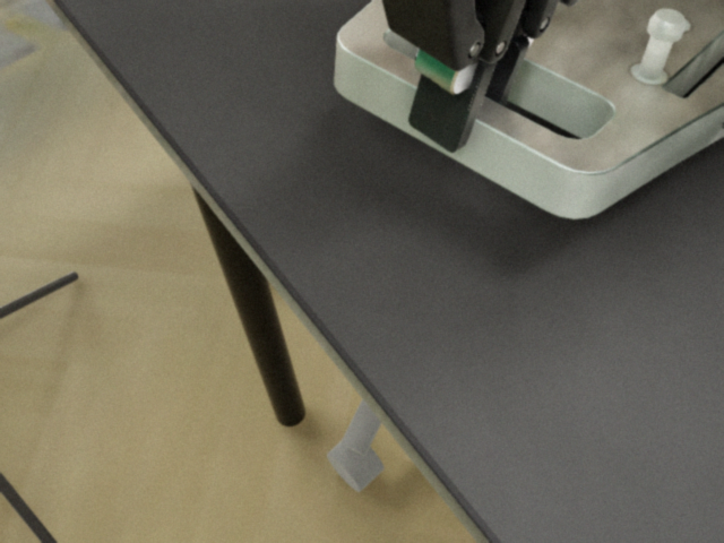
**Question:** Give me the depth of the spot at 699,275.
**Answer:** 36.4 cm

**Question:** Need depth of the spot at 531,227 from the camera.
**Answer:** 38.3 cm

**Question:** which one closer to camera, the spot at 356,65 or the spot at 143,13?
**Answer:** the spot at 356,65

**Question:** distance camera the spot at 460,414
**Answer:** 33.9 cm

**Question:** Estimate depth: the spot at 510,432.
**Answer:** 33.4 cm

